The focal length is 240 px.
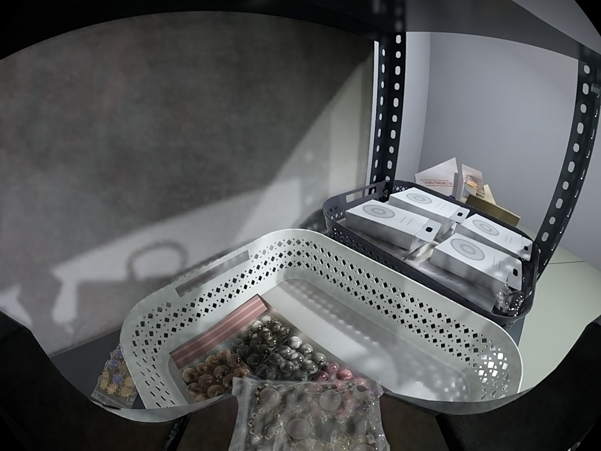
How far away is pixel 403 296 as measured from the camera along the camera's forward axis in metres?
0.292

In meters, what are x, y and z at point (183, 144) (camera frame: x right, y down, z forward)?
(-0.127, -0.088, 0.236)

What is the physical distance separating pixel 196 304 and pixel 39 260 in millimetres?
203

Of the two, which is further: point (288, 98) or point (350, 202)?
point (350, 202)

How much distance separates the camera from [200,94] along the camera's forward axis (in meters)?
0.223

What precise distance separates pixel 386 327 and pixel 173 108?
340 millimetres

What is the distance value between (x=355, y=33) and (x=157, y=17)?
28.6cm

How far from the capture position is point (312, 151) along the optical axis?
359mm

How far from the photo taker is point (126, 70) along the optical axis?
0.160 m

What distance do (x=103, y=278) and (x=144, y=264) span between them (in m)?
0.059

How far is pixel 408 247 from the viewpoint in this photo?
1.033ft

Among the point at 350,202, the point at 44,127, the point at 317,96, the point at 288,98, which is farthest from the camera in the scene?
the point at 350,202

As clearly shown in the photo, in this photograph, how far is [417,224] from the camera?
32.7cm

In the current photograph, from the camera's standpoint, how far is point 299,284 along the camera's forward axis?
1.076 feet

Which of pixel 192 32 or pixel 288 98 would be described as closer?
pixel 192 32

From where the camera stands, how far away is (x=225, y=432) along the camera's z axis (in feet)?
0.255

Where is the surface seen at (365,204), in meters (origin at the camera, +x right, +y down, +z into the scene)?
(0.104, -0.034, 0.383)
